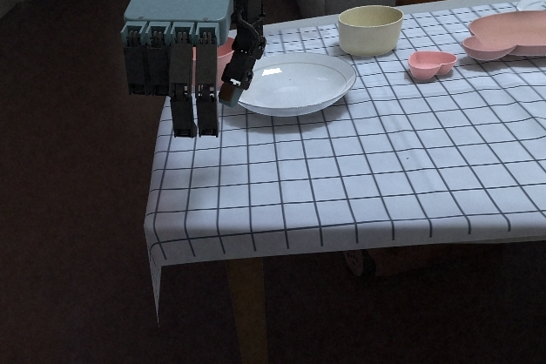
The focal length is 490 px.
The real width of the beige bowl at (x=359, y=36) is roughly 4.0 inches.
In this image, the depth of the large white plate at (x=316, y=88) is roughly 30.1 inches.
